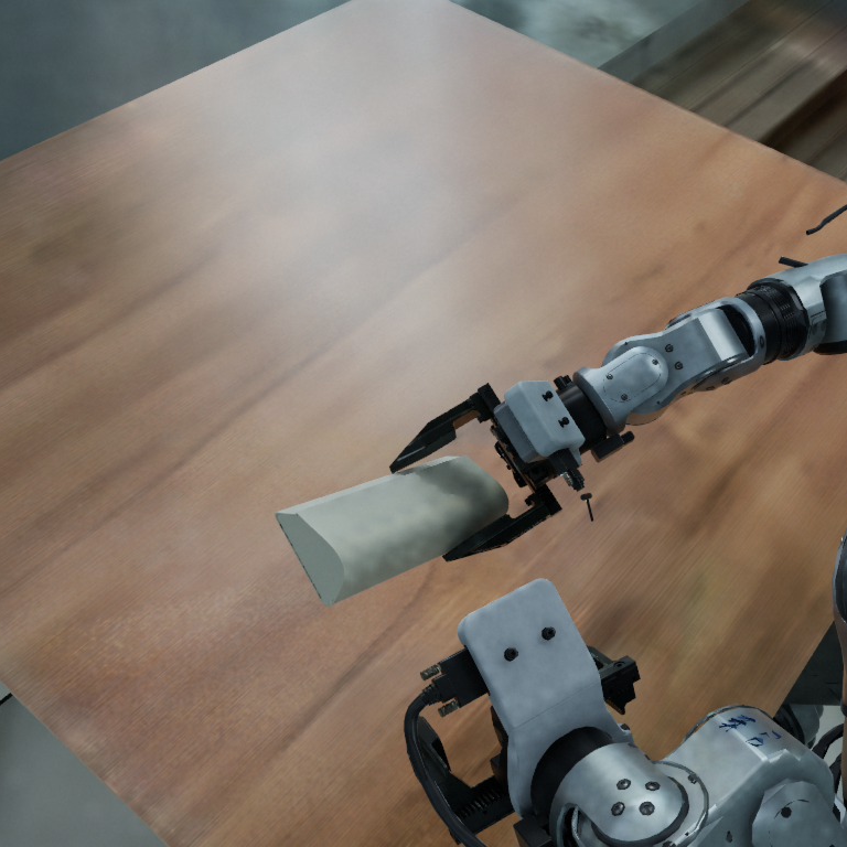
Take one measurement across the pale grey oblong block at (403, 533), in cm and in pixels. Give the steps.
Real size ≈ 6.6 cm
Opposite edges: (378, 478), (418, 565)
Apparent size = sqrt((418 - 378)^2 + (565 - 478)^2) = 96 px
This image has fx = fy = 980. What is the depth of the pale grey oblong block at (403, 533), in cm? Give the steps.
Distance from the camera = focal length * real size / apparent size = 980 * 6.6 / 96 = 67.4 cm
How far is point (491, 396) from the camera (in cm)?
68.3
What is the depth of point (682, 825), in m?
0.382
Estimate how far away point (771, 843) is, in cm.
38.9
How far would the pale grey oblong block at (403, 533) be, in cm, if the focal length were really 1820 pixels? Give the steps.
Distance from the camera = focal length * real size / apparent size = 1820 * 6.6 / 96 = 125.1 cm
